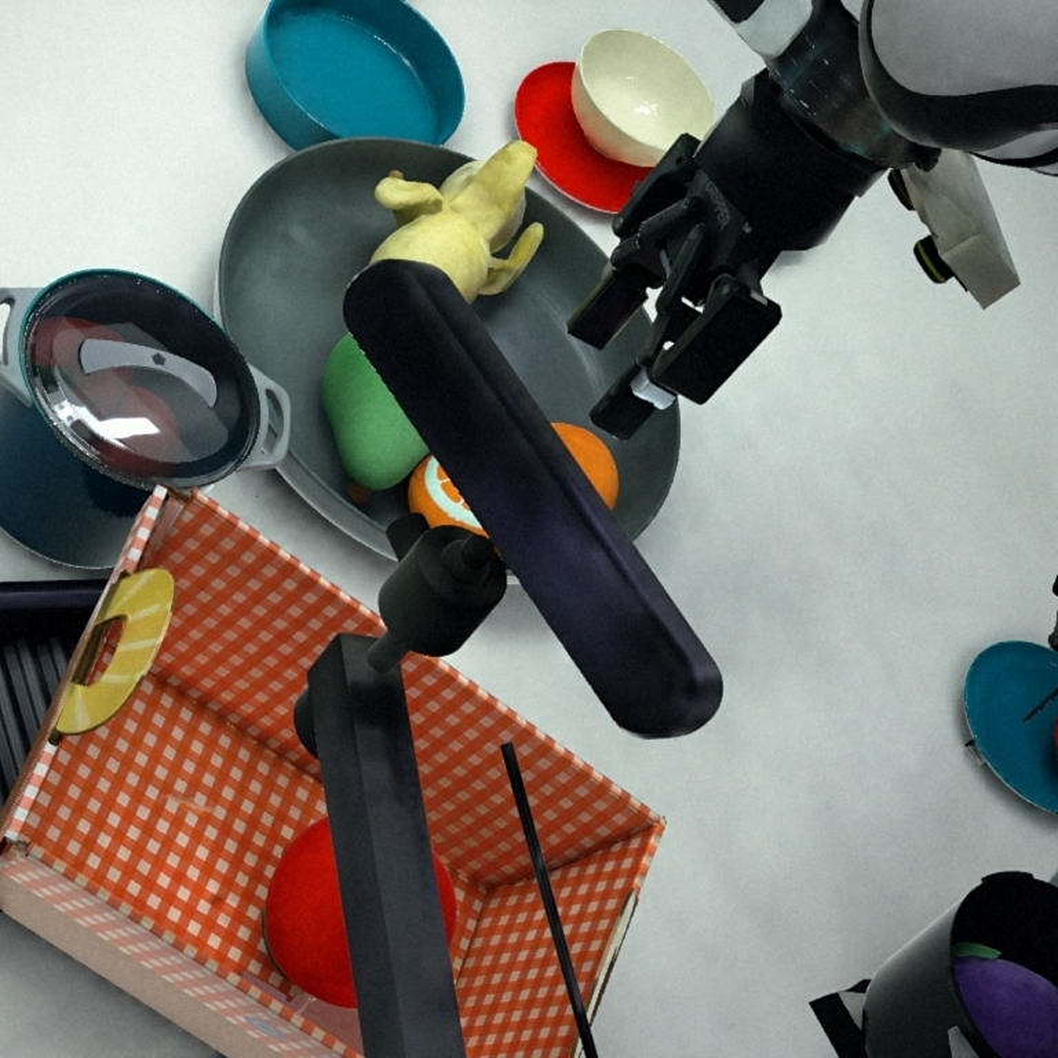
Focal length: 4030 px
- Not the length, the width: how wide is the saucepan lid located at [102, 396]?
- 0.11 metres
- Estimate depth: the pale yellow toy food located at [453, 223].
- 1.93 metres
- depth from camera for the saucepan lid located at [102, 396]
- 1.74 metres
